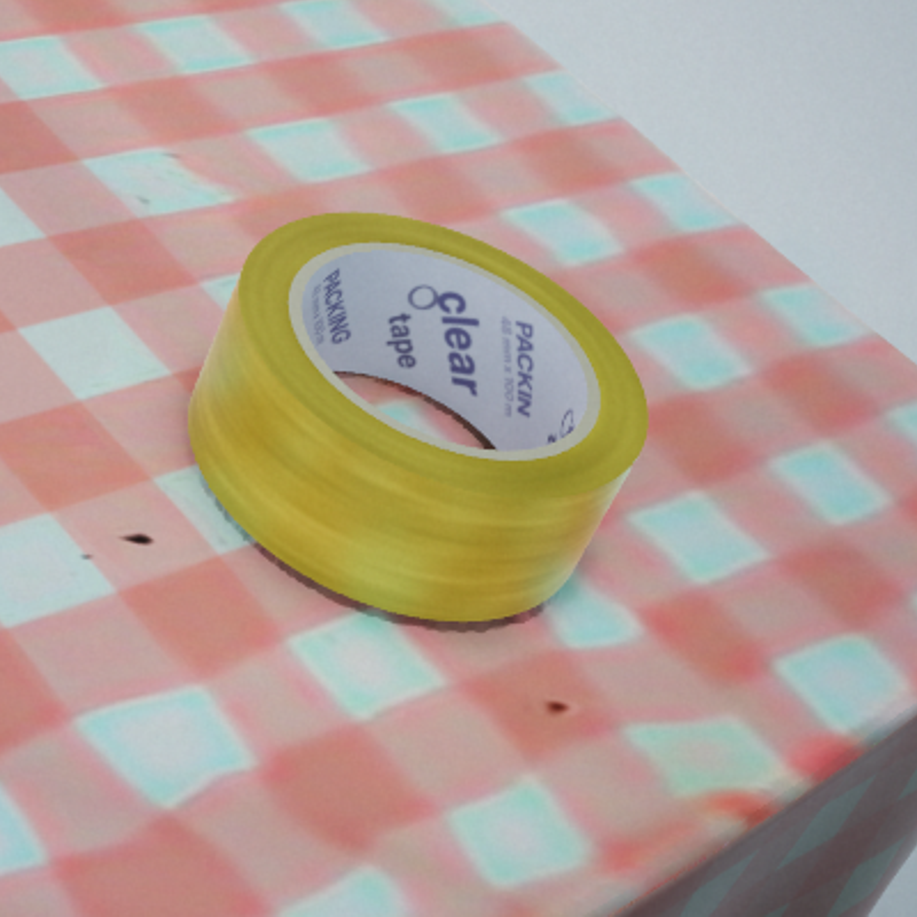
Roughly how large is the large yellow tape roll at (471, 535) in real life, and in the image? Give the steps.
Actual size ≈ 10.4 cm
Opposite edges: (220, 322), (604, 514)
Size in the image = √((604 − 220)² + (514 − 322)²) = 429 px
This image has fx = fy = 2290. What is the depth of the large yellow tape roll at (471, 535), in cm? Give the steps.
Distance = focal length × actual size / size in the image = 2290 × 10.4 / 429 = 55.5 cm
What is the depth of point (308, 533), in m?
0.55
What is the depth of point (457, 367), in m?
0.62
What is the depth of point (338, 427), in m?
0.54
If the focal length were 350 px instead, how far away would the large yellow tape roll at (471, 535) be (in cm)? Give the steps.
Distance = focal length × actual size / size in the image = 350 × 10.4 / 429 = 8.5 cm
